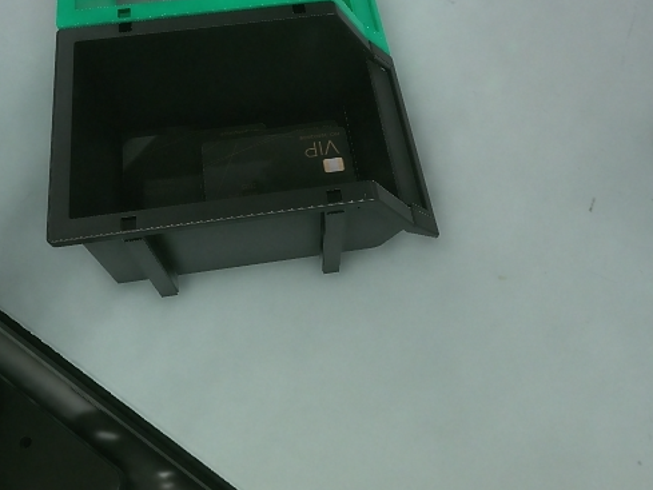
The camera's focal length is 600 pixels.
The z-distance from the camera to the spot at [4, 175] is 35.3 cm.
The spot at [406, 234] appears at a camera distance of 34.4 cm.
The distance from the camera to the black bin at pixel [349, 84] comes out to 35.7 cm.
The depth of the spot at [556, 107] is 38.1 cm.
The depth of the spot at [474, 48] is 40.0 cm.
